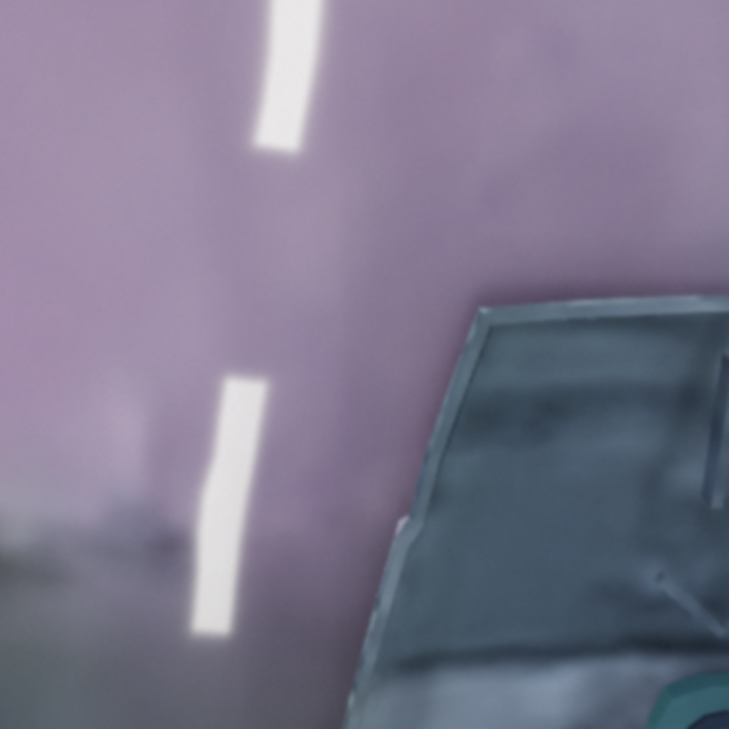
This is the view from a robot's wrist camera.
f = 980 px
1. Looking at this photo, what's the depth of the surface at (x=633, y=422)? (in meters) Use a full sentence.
The photo places the surface at (x=633, y=422) at a depth of 0.099 m.
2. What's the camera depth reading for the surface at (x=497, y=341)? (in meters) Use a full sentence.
From the viewpoint of this photo, the surface at (x=497, y=341) is 0.092 m away.
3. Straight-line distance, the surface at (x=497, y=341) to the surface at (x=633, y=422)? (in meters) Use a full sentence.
The distance from the surface at (x=497, y=341) to the surface at (x=633, y=422) is 0.018 m.
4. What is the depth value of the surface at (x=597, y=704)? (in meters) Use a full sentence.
Relative to the camera, the surface at (x=597, y=704) sits at a depth of 0.114 m.
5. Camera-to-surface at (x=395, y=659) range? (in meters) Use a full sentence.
The camera's distance to the surface at (x=395, y=659) comes out to 0.102 m.
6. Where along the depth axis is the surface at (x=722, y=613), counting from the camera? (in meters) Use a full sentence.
The depth of the surface at (x=722, y=613) is 0.110 m.
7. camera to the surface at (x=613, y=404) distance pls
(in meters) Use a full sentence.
From the lens, the surface at (x=613, y=404) is about 0.098 m away.
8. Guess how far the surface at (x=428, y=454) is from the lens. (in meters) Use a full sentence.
Looking through the camera, the surface at (x=428, y=454) is about 0.096 m away.
